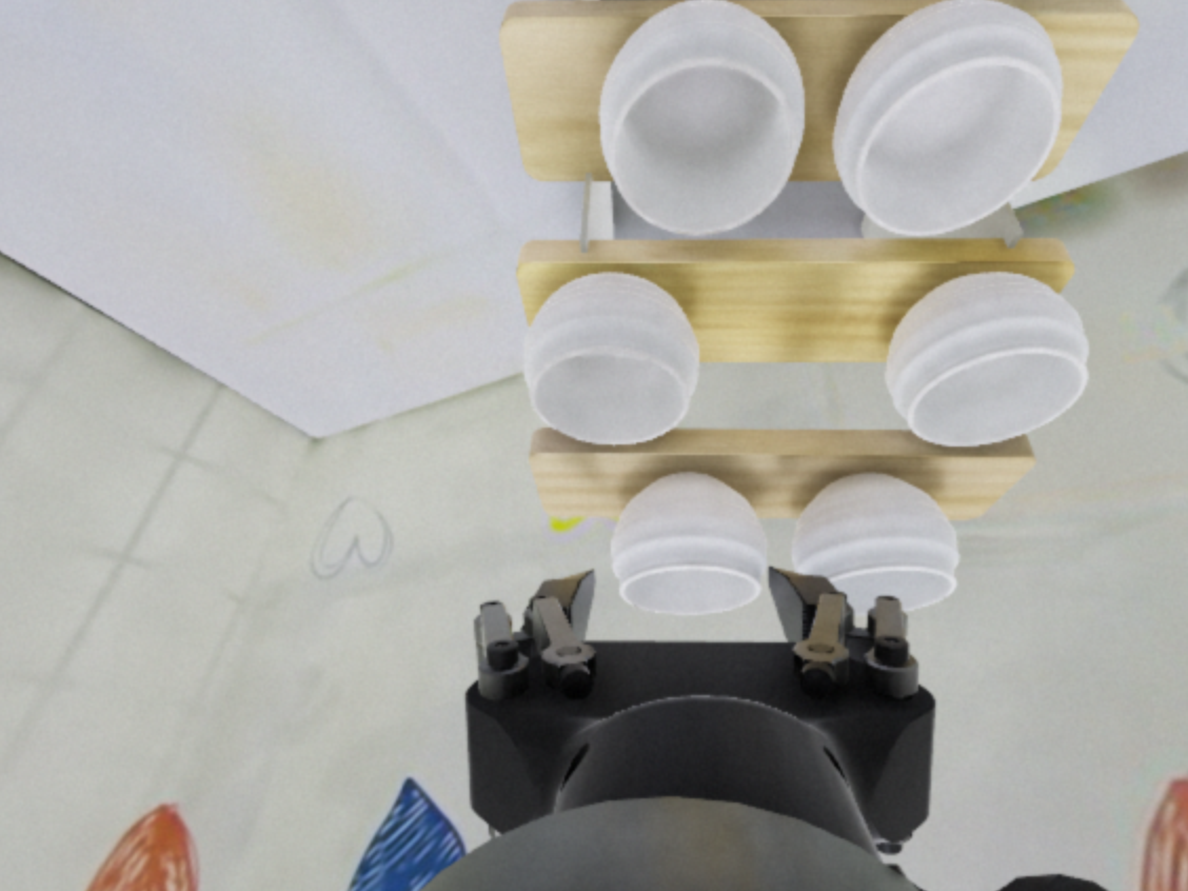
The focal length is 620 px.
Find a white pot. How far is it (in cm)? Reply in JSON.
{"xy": [698, 548], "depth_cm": 21.5}
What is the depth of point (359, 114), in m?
0.310
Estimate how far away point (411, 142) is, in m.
0.322
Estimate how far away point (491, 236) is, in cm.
37.3
